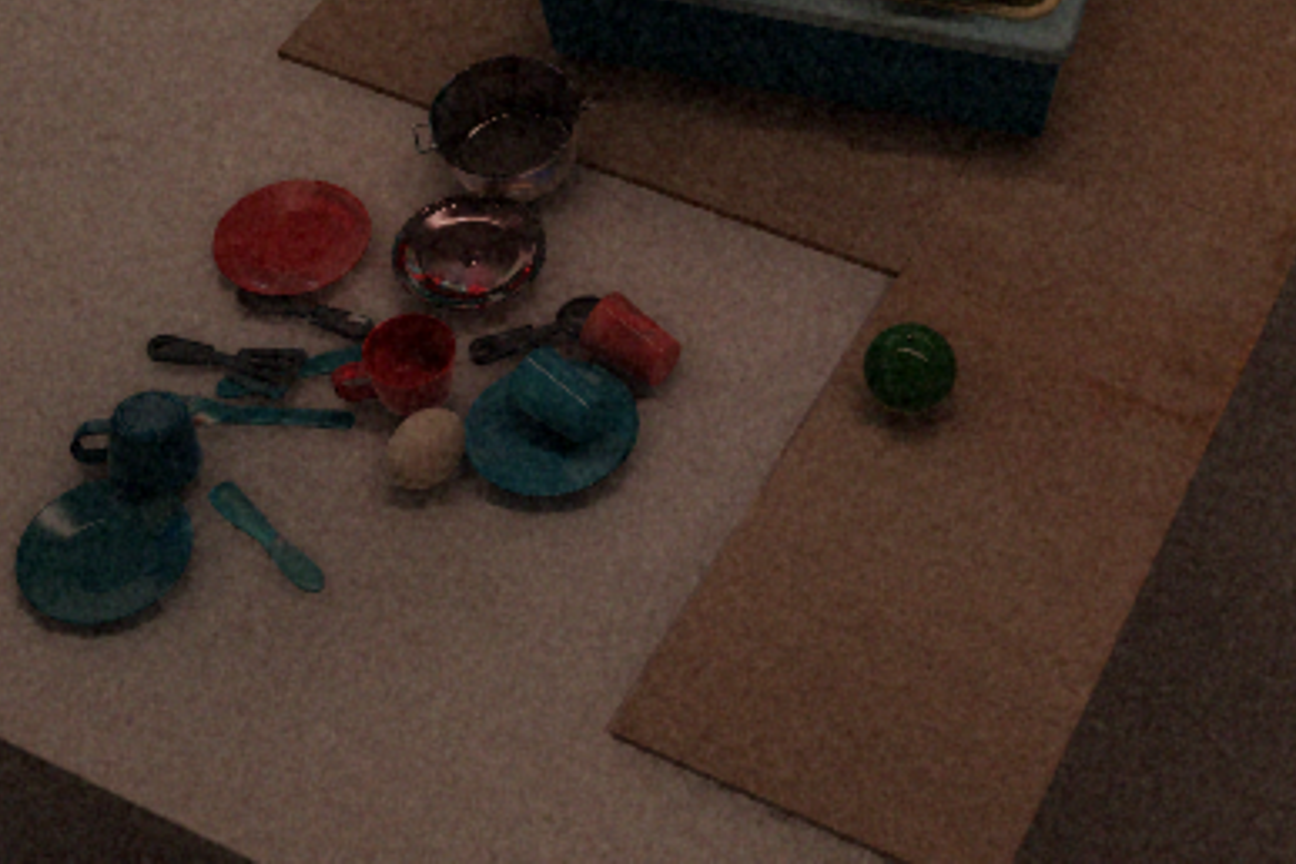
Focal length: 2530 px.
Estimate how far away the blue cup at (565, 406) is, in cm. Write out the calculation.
Physical size ≈ 6.3 cm
Edges: (519, 364), (595, 434)
Size in the image = √((595 - 519)² + (434 - 364)²) = 103 px
Depth = focal length × physical size / size in the image = 2530 × 6.3 / 103 = 154.7 cm
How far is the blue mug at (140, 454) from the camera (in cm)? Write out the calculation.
Physical size ≈ 5.9 cm
Edges: (117, 407), (161, 494)
Size in the image = √((161 - 117)² + (494 - 407)²) = 97 px
Depth = focal length × physical size / size in the image = 2530 × 5.9 / 97 = 153.9 cm
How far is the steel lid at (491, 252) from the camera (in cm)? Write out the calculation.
Physical size ≈ 10.0 cm
Edges: (392, 252), (545, 252)
Size in the image = 545 - 392 = 153 px
Depth = focal length × physical size / size in the image = 2530 × 10.0 / 153 = 165.4 cm
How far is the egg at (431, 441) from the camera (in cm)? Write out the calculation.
Physical size ≈ 5.3 cm
Edges: (395, 478), (458, 415)
Size in the image = √((458 - 395)² + (478 - 415)²) = 89 px
Depth = focal length × physical size / size in the image = 2530 × 5.3 / 89 = 150.7 cm
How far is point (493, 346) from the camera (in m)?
1.612
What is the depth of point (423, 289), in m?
1.628
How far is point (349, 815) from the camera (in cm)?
138.2
